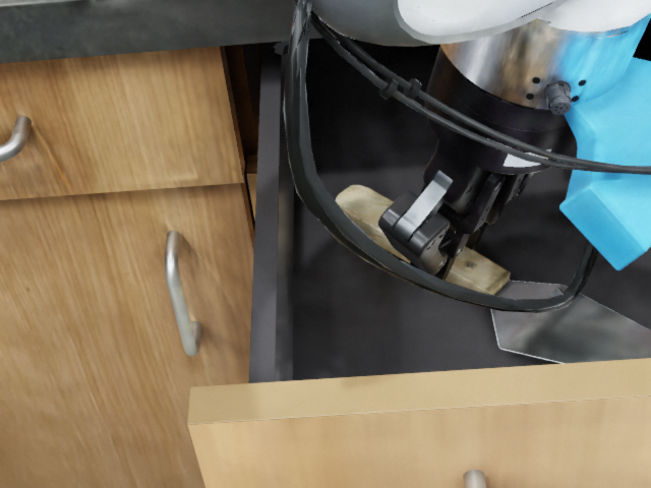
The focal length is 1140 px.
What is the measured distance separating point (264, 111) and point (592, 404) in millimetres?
273

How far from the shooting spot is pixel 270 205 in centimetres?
59.5

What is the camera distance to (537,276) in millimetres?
647

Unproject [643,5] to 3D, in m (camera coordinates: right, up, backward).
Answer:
(0.124, 0.093, -0.447)

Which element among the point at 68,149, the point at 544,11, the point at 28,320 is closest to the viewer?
the point at 544,11

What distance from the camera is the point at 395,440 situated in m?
0.482

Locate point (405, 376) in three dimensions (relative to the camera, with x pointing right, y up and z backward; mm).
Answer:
(33, -56, -479)

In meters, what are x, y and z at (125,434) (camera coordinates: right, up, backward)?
(-0.168, -0.161, -0.965)

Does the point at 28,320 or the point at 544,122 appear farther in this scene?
the point at 28,320

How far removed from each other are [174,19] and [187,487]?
0.518 m

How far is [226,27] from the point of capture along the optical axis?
0.640 metres

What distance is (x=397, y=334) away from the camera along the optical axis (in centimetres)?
62.5

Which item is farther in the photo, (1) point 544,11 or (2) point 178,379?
(2) point 178,379

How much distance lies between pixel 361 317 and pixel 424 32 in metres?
0.274

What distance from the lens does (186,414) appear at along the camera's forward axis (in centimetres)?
94.5

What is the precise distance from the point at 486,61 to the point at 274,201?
16.5 cm

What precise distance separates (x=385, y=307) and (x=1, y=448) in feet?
1.573

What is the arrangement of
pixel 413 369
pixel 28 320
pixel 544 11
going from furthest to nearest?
pixel 28 320 → pixel 413 369 → pixel 544 11

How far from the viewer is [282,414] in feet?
1.544

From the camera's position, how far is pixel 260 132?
63.7 centimetres

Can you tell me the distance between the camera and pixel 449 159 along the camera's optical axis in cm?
53.6

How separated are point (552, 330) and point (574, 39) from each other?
206mm

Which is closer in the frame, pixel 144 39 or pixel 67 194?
pixel 144 39
